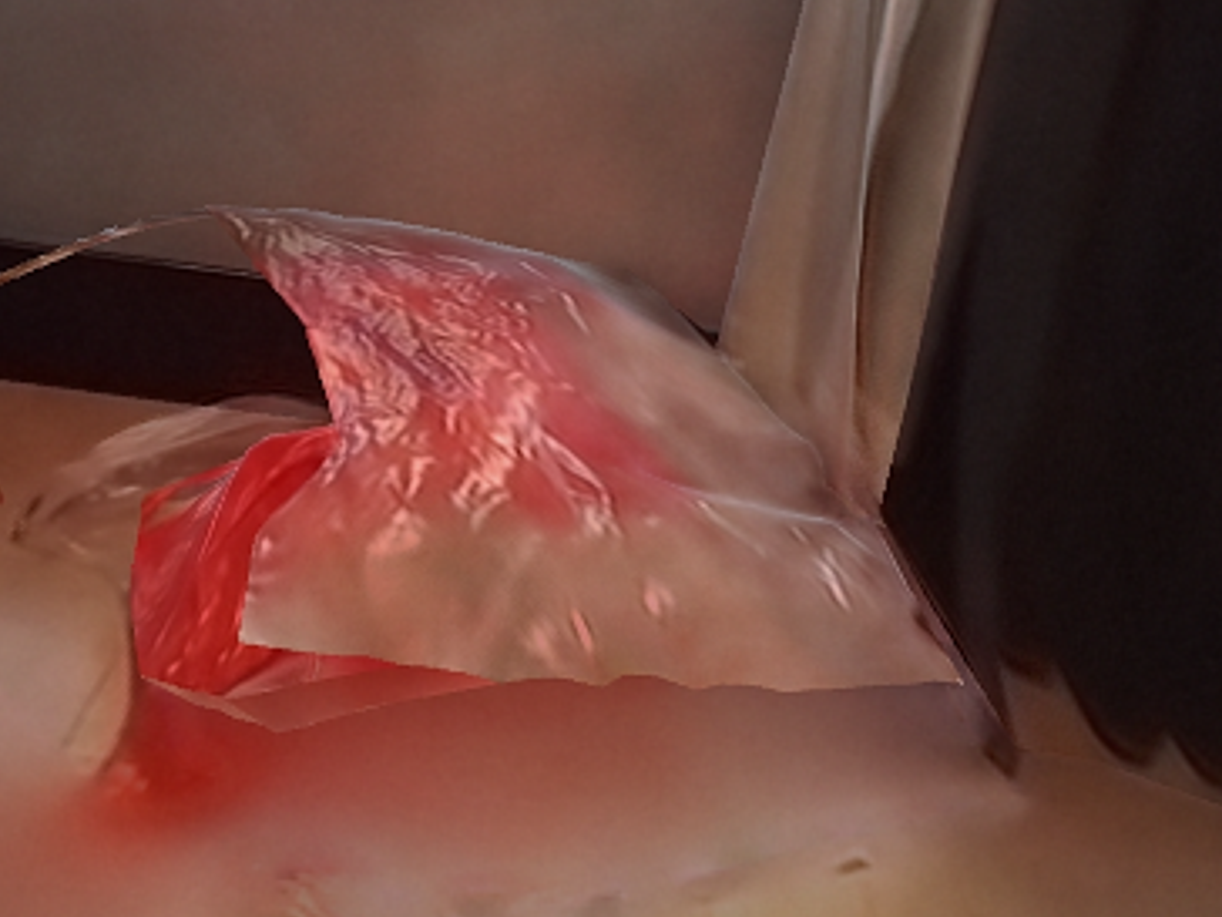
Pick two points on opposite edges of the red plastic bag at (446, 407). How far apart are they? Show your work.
Real span: about 24.0 cm
Endpoints: (434, 228), (466, 688)
Span in the image = sqrt((466 - 434)^2 + (688 - 228)^2) = 461 px
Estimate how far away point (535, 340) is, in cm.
69.2
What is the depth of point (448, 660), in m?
0.562
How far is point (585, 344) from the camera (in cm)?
72.9
